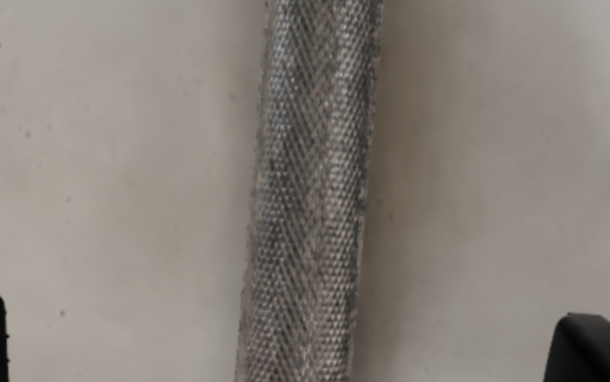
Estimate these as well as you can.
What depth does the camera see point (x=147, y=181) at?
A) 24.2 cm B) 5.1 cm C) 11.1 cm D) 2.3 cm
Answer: A)
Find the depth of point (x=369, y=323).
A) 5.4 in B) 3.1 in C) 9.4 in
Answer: C)
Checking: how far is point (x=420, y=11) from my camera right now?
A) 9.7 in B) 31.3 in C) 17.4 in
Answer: A)
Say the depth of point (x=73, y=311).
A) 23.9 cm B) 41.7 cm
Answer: A)
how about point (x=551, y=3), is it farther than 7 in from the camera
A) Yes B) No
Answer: A)
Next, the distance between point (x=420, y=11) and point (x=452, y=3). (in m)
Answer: 0.008 m.
